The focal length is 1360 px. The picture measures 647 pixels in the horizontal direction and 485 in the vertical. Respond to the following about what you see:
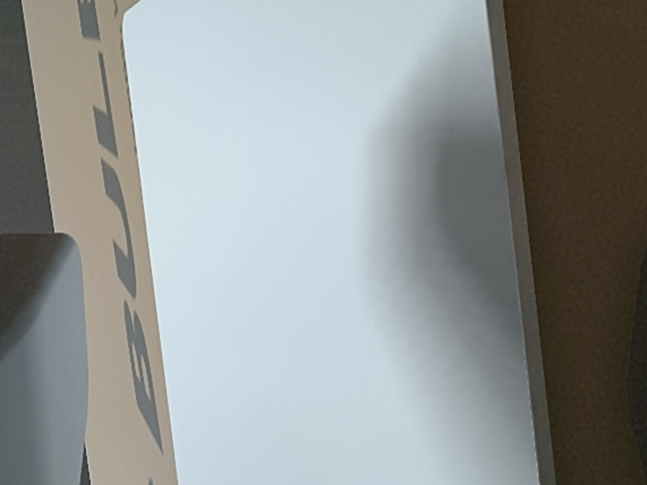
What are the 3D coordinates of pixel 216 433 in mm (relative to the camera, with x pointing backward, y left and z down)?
(-124, 10, 17)

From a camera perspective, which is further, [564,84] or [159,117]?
[159,117]

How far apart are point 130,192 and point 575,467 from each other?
0.267 ft

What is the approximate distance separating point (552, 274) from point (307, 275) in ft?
0.056

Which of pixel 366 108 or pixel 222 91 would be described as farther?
pixel 222 91

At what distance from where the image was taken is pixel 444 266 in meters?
0.070

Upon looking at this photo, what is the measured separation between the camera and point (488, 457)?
6.8 centimetres

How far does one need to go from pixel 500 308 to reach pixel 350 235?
0.020m

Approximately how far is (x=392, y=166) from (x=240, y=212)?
3.3 cm

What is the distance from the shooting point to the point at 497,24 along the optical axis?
62 millimetres

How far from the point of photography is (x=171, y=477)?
15.9 cm

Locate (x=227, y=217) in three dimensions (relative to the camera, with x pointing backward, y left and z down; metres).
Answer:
(-0.111, 0.008, -0.002)

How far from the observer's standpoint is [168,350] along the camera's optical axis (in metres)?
0.141

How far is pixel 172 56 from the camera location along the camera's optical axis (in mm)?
122

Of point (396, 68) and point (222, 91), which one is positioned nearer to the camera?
point (396, 68)

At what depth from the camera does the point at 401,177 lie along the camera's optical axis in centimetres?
7.4

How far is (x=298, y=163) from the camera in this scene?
91mm
